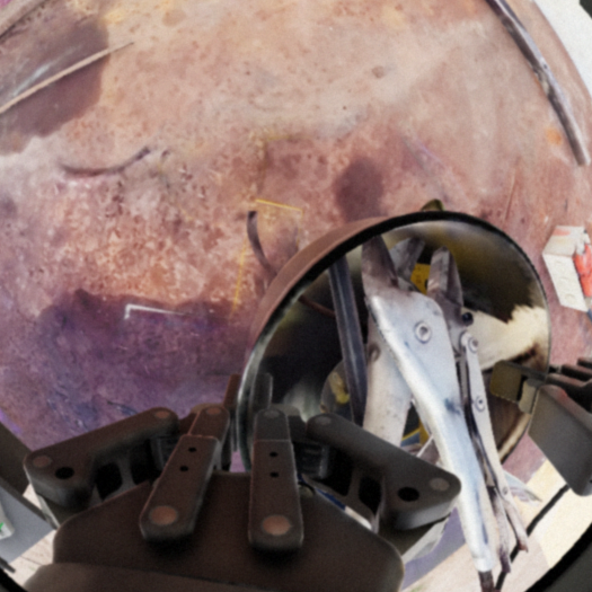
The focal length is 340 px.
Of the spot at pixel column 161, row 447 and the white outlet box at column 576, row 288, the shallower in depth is the spot at pixel column 161, row 447.
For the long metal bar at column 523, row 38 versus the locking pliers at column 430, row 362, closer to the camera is the locking pliers.
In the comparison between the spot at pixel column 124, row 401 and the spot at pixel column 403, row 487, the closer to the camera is the spot at pixel column 403, row 487.
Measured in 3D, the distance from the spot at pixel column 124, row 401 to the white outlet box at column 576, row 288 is 53.1 cm.
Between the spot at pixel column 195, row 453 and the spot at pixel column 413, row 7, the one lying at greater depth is the spot at pixel column 413, row 7.
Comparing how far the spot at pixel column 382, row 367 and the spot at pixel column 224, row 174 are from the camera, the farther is the spot at pixel column 224, row 174.
